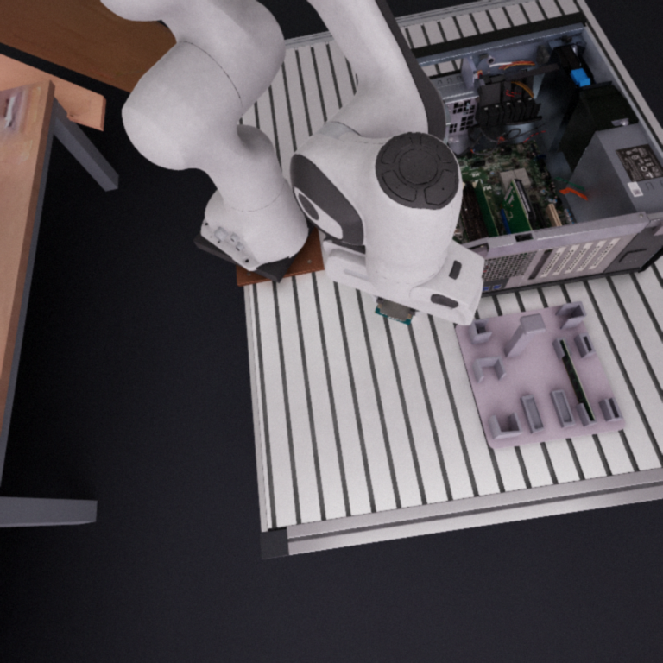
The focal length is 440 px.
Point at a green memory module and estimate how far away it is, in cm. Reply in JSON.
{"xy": [577, 392], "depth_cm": 69.8}
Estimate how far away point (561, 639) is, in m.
1.225
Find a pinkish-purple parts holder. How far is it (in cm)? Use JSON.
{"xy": [517, 357], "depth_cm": 74.5}
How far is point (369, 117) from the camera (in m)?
0.413
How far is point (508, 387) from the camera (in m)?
0.729
